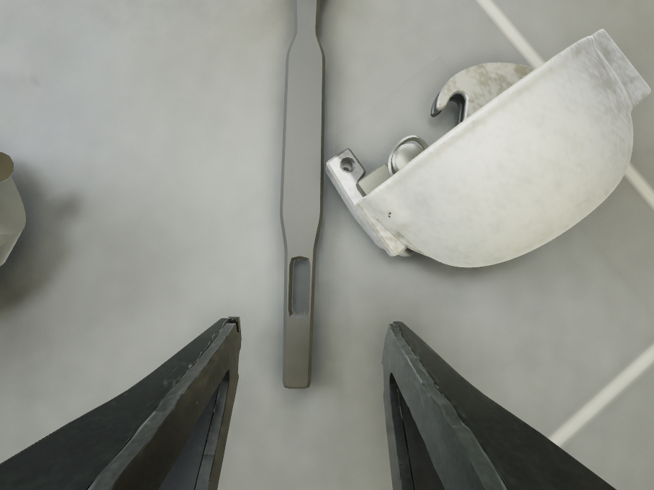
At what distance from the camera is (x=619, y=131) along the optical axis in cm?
8.7

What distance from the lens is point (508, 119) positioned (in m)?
0.083

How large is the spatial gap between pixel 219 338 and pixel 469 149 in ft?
0.256

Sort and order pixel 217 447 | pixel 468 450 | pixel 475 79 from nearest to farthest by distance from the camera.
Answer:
1. pixel 468 450
2. pixel 217 447
3. pixel 475 79

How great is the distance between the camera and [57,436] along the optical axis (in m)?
0.046

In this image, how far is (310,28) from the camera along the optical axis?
0.125 meters

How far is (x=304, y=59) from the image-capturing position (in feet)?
0.408

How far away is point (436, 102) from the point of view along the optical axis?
127 mm

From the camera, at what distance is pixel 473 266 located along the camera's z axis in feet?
0.353

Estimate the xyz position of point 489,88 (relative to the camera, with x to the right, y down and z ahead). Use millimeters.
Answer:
(60, -58, 123)

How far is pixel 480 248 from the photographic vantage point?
9.6 cm

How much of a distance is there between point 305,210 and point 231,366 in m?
0.059

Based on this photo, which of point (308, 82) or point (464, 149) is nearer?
point (464, 149)

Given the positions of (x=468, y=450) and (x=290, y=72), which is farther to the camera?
(x=290, y=72)

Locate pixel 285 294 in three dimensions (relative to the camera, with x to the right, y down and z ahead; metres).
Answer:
(-0.015, 0.018, 0.121)

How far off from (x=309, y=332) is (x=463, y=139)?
7.9cm

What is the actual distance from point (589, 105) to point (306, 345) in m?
0.108

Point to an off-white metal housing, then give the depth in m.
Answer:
[504, 184], 0.085 m
